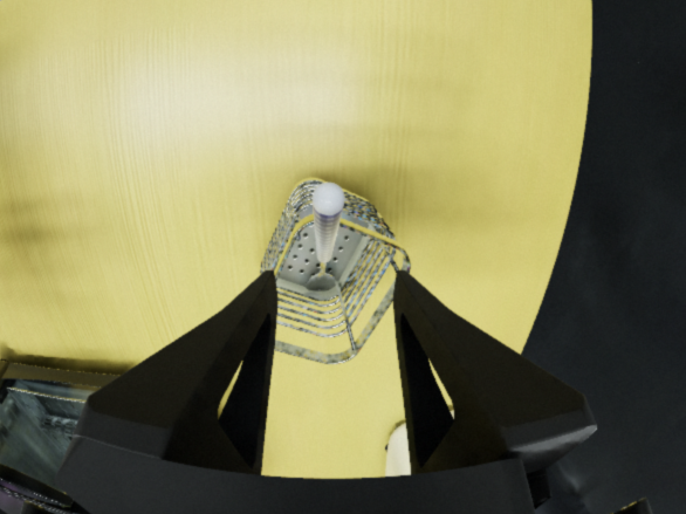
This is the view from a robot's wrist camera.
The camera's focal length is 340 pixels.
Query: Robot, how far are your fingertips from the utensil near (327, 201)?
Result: 3.4 cm
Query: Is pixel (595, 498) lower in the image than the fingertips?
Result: yes
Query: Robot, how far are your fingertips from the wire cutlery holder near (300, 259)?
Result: 18.1 cm
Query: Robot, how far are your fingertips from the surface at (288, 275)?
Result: 18.9 cm
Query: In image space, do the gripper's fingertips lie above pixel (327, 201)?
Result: no
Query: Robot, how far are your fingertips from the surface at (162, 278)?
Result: 24.7 cm
